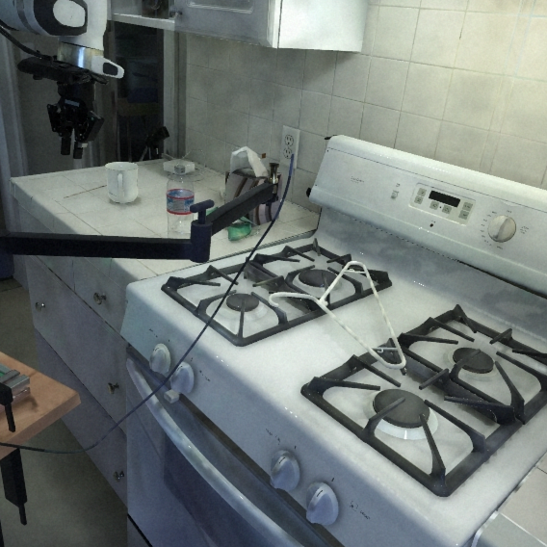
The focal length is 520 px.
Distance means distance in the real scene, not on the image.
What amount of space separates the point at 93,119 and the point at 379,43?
2.243 ft

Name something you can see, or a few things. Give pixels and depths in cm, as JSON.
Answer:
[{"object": "stove knob", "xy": [325, 502], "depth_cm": 70.0}, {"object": "burner grate", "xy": [319, 385], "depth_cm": 79.9}]

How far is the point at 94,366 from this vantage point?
4.721 ft

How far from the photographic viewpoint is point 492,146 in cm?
110.1

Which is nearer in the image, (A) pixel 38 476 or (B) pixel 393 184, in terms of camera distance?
(B) pixel 393 184

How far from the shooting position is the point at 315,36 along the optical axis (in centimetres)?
115.5

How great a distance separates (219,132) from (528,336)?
3.870ft

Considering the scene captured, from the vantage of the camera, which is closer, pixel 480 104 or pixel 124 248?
pixel 124 248

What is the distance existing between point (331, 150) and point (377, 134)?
0.412 ft

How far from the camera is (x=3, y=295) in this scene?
2.72m

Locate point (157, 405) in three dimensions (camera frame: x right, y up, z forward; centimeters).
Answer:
(-21.3, -24.3, 96.9)

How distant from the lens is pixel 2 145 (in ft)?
8.12

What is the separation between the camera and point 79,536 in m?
1.56

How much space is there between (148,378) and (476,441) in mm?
621

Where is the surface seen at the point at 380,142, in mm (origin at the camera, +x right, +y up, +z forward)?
(269, 330, 1305)

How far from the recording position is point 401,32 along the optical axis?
1.19 meters

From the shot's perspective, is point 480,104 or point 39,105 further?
point 39,105

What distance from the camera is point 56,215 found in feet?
4.45
